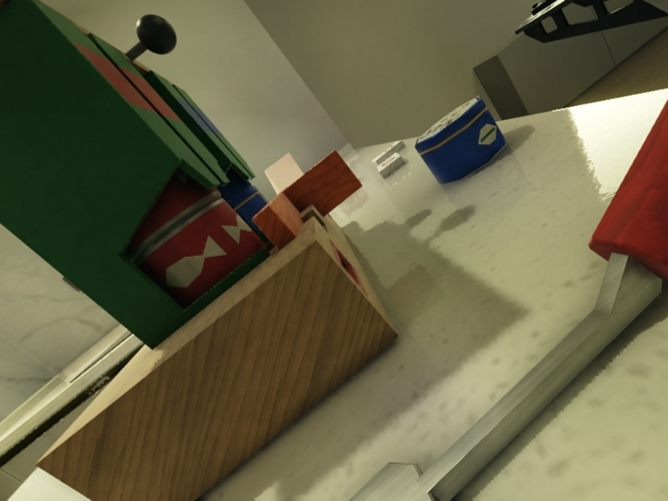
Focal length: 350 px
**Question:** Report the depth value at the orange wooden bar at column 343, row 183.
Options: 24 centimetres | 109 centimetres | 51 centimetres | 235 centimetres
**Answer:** 24 centimetres

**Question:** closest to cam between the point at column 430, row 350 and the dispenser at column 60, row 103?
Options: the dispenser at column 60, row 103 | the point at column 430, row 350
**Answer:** the point at column 430, row 350

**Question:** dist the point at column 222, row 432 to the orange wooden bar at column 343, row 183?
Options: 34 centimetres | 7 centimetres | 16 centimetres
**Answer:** 16 centimetres

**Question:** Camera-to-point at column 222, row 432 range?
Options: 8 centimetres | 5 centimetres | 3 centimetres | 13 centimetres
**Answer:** 13 centimetres

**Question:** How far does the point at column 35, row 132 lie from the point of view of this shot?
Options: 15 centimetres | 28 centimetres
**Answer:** 15 centimetres

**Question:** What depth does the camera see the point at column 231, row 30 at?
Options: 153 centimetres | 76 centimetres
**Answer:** 153 centimetres

